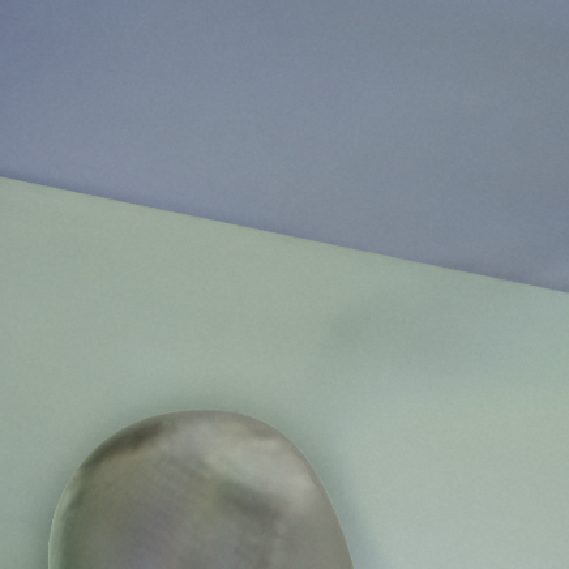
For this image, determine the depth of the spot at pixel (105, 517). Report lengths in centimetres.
Looks like 15.8 cm.
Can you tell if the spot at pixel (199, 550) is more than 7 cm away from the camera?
Yes
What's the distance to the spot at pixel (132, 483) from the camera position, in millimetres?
Somewhere near 159 mm.
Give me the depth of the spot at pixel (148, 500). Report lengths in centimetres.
It's 15.7 cm away.
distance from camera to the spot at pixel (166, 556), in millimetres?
153 mm from the camera.
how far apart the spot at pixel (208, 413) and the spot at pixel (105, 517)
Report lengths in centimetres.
approx 2.5 cm
